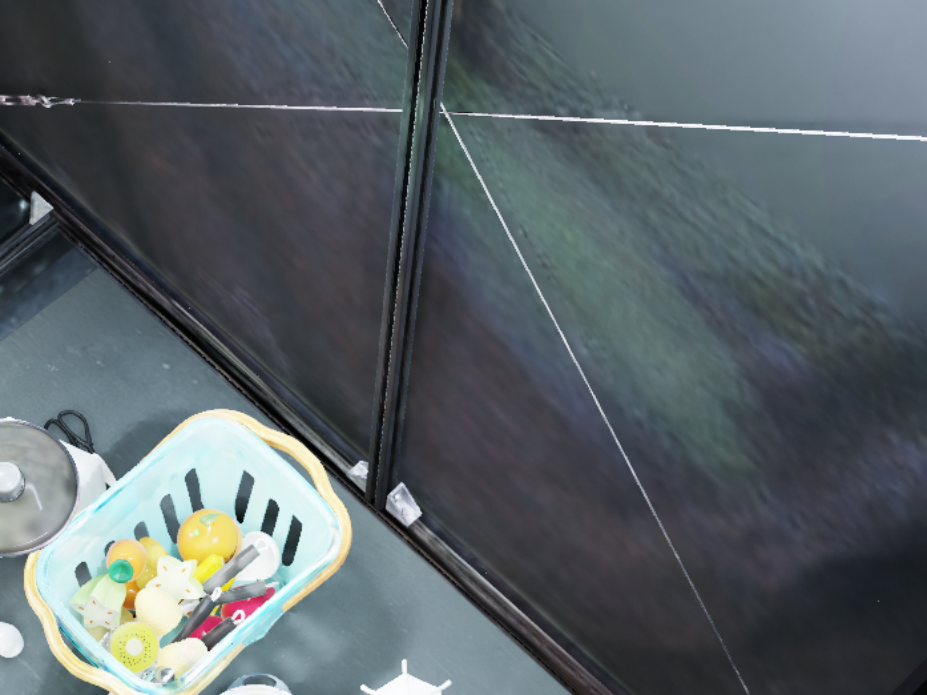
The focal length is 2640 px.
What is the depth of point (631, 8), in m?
1.628
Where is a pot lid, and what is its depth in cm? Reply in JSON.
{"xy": [31, 509], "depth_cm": 213.3}
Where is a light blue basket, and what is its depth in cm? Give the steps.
Location: (124, 506)
Endpoints: (64, 666), (312, 452)
Apparent size = √((312 − 64)² + (666 − 452)²) = 328 px
Physical size ≈ 29.3 cm
Depth = focal length × physical size ÷ apparent size = 2640 × 29.3 ÷ 328 = 235.8 cm
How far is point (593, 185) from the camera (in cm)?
180.3
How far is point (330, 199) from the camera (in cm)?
212.8
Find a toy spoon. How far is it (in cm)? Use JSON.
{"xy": [4, 641], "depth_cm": 236.4}
